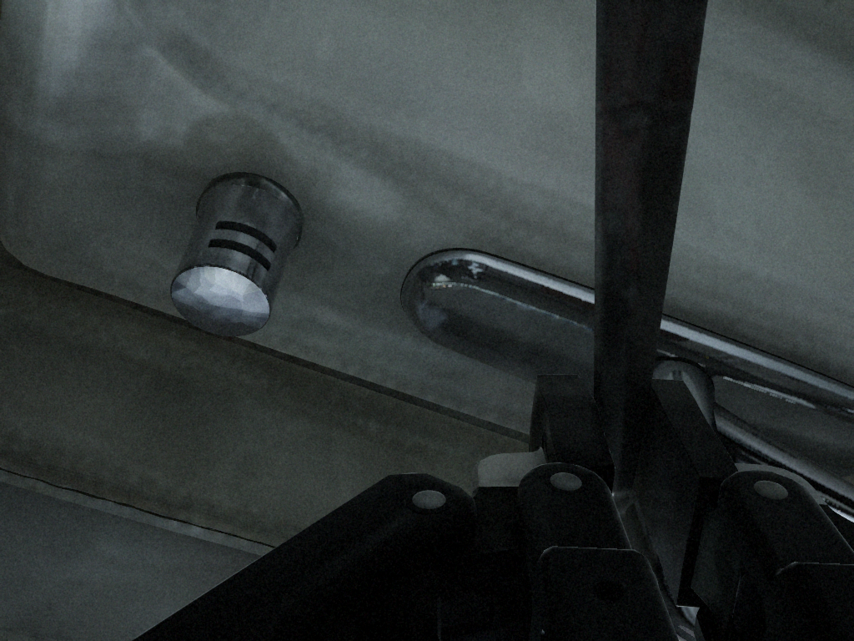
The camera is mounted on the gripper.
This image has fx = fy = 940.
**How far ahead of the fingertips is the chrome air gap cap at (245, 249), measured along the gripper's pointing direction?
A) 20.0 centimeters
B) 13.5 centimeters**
A) 20.0 centimeters

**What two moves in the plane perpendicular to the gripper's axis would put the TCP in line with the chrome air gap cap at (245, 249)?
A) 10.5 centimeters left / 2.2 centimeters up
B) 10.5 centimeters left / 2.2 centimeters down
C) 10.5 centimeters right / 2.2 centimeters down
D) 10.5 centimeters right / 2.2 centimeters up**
B) 10.5 centimeters left / 2.2 centimeters down

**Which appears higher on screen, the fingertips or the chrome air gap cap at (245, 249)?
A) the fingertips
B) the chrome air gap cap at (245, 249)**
B) the chrome air gap cap at (245, 249)

